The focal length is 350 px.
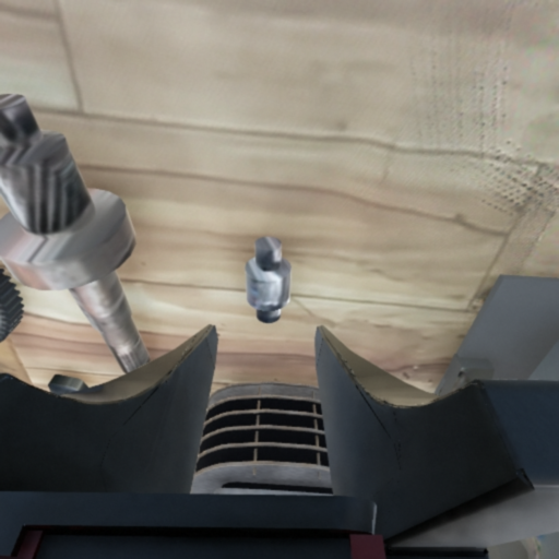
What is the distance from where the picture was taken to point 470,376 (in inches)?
8.18

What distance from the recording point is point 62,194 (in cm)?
11.9

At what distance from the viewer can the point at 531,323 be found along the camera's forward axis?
0.635 feet

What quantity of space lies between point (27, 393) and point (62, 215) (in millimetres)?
99

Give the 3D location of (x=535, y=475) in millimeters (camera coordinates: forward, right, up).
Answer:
(31, 23, -17)

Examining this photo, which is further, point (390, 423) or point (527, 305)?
point (527, 305)

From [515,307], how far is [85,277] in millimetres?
207

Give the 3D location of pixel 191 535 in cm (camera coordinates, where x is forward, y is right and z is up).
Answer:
(2.9, -0.7, -2.2)

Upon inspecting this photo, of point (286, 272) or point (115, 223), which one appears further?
point (286, 272)

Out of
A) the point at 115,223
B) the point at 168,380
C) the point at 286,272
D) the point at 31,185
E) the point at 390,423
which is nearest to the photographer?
the point at 390,423

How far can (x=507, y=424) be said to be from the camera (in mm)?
34

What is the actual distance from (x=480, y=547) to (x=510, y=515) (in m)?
0.038

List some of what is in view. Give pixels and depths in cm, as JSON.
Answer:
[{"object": "silver metal fitting", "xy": [266, 292], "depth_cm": 16.0}, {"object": "splined shaft", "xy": [79, 222], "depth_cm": 12.8}]

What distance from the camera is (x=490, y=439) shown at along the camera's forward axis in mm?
35

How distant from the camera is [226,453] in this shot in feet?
0.616

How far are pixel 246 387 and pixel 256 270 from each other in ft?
0.297

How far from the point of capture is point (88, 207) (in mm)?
131

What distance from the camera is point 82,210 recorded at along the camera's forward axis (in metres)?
0.128
